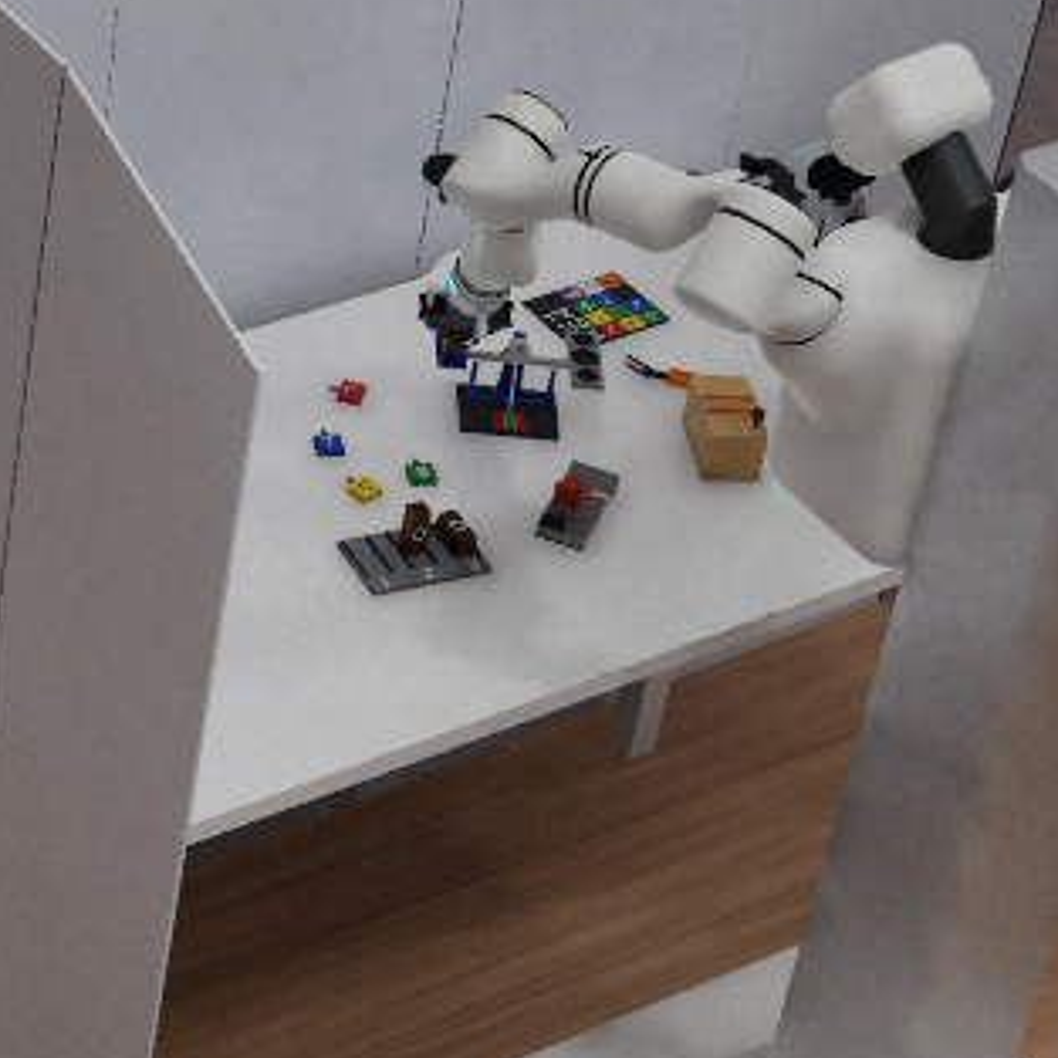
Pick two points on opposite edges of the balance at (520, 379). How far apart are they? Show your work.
Real span ≈ 10.2 cm
Edge pixels: (520, 331), (520, 438)
Span in the image = 438 − 331 = 107 px
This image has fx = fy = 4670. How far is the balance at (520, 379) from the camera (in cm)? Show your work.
Depth = focal length × real span / span in the image = 4670 × 10.2 / 107 = 445.2 cm
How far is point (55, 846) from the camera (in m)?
3.86
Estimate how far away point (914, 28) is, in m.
4.94
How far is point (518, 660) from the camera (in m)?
4.21
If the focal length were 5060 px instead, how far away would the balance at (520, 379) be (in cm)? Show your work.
Depth = focal length × real span / span in the image = 5060 × 10.2 / 107 = 482.4 cm
